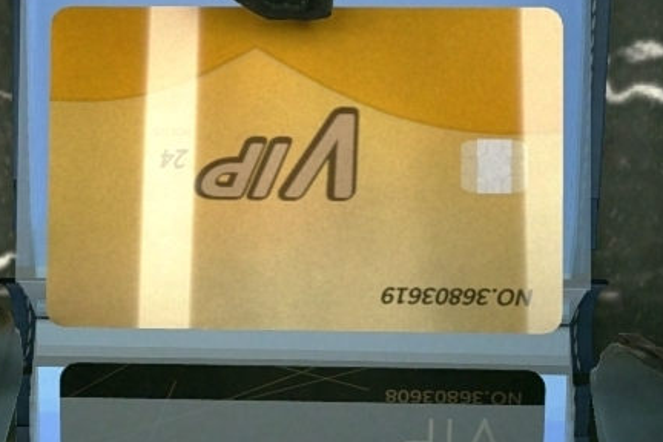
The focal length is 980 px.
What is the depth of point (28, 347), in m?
0.18
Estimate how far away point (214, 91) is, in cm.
16.4
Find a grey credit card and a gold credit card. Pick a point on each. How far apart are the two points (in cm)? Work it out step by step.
Grey credit card: at (370, 381), depth ≈ 17.2 cm
Gold credit card: at (270, 197), depth ≈ 16.3 cm
Difference in the image plane ≈ 3.7 cm
Depth difference = 17.2 - 16.3 = 0.9 cm
Distance = √(difference in the image plane² + depth difference²) = √(3.7² + 0.9²) = 3.8 cm
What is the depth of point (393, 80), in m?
0.16
